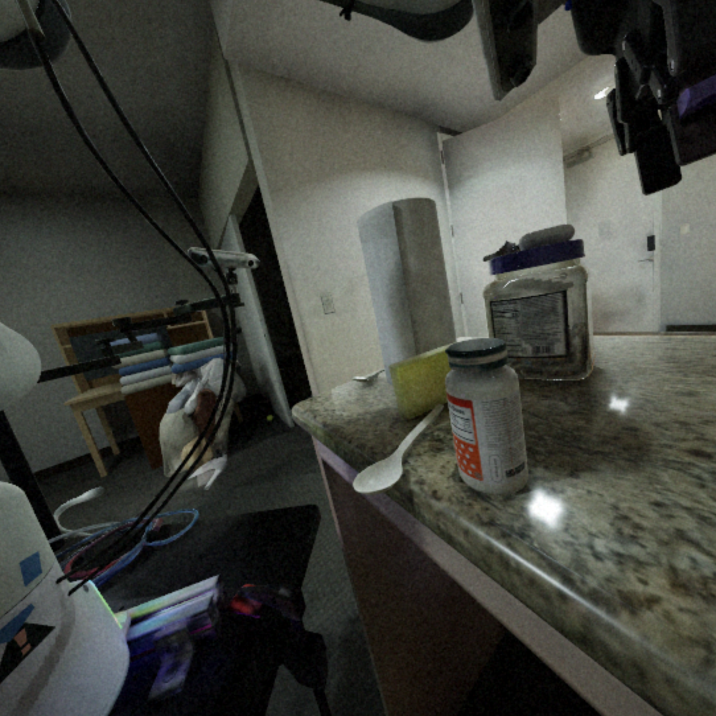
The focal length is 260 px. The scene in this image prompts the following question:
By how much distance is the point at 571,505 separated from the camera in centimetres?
16.3

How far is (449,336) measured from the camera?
1.353 ft

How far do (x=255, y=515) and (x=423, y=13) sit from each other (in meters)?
0.779

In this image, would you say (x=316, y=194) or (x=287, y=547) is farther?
(x=316, y=194)

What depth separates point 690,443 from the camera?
182 millimetres

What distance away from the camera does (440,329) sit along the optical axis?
40.1 centimetres

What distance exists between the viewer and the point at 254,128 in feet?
4.754

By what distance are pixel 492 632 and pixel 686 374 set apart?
974mm

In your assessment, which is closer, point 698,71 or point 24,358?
point 698,71

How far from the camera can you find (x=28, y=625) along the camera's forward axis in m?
0.248

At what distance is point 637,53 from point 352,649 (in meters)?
1.420

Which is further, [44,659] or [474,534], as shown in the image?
[44,659]

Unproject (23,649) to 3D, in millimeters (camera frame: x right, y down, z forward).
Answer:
(-260, 227, 243)

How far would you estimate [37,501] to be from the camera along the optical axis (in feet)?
1.980

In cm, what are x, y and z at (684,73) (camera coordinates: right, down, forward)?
(19.0, -16.5, 12.7)

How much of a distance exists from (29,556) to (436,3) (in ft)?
2.010

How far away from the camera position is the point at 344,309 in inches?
72.04
